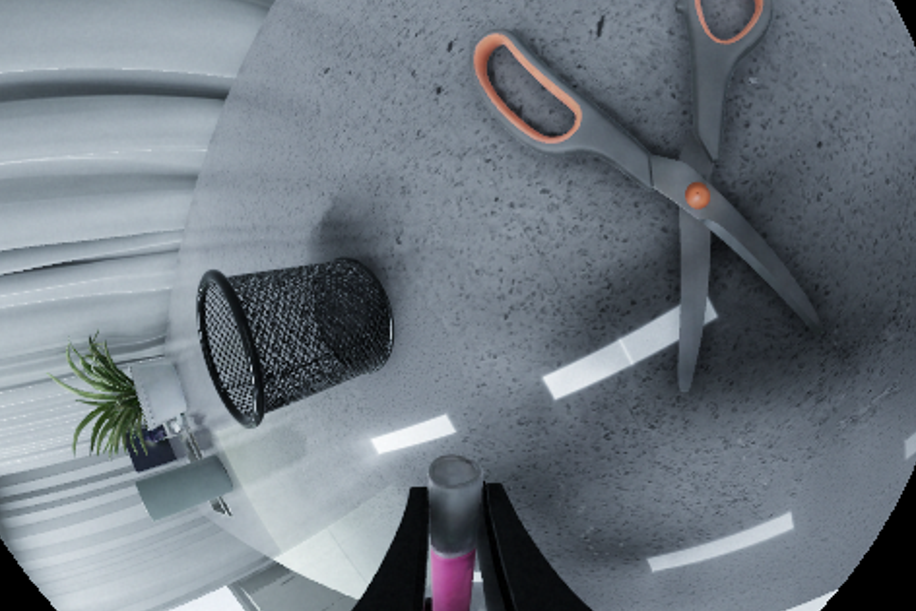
how far to strafe and how far to raise or lower to aim at the black mesh bin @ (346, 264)
Use a full sentence.
Answer: To face the black mesh bin head-on, the hand should translate 63mm left and 32mm up.
Tell me the distance from the viewpoint to the black mesh bin. Use a full sentence.
Answer: From where the picture was taken, the black mesh bin is about 222mm away.
